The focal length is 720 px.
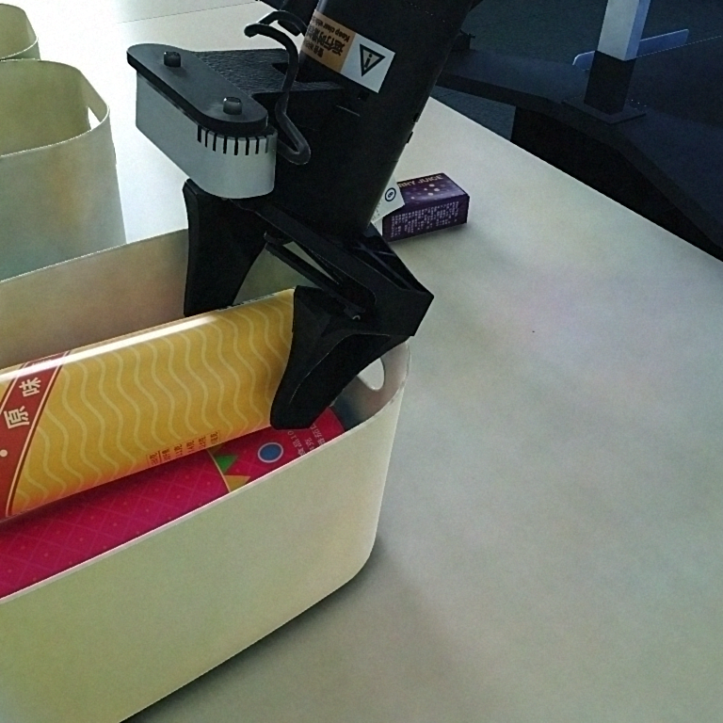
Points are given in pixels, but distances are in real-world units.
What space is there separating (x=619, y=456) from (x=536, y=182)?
0.375 meters

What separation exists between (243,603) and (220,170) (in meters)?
0.195

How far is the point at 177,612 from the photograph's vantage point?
29.7 centimetres

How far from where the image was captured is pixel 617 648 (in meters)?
0.374

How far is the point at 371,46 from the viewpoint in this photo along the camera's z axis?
0.271 m

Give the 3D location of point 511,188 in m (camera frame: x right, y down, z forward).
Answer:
(0.154, -0.177, 0.741)

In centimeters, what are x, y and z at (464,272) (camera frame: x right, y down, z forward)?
(8.9, -7.7, 62.6)

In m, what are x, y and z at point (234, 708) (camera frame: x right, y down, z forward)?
(-0.061, 0.167, 0.347)

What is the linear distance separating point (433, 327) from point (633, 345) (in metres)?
0.154

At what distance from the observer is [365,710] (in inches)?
13.71

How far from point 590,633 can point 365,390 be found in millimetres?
174

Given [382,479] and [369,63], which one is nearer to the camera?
[369,63]

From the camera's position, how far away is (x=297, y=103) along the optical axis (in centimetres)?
26.6

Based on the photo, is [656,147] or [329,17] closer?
[329,17]

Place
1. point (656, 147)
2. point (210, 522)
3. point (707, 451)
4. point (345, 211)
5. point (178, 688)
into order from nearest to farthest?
point (210, 522)
point (345, 211)
point (178, 688)
point (707, 451)
point (656, 147)

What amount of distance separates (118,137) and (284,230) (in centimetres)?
60.0

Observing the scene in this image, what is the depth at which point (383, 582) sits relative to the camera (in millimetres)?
400

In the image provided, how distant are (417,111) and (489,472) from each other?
9.69 inches

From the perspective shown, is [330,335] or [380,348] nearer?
[330,335]

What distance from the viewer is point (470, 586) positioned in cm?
39.9

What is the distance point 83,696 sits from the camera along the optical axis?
299 millimetres

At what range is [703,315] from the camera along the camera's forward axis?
0.588m

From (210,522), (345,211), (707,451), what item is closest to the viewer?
(210,522)
